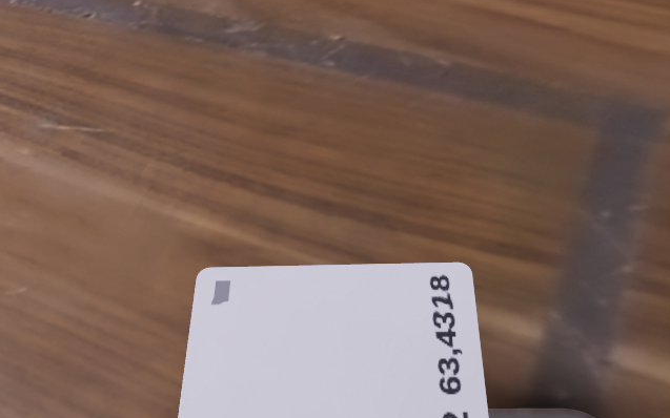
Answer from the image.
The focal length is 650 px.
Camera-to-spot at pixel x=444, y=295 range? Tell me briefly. Around 12.4 cm.
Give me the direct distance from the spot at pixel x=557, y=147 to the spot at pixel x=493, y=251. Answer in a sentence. It's about 4.9 cm.
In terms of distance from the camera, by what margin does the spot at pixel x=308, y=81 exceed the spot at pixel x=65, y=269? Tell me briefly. About 4.0 cm further away.
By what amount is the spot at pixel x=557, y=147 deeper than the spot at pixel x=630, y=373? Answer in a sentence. Depth difference is 4.6 cm.
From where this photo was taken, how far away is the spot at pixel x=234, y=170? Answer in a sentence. The depth is 23.8 cm.
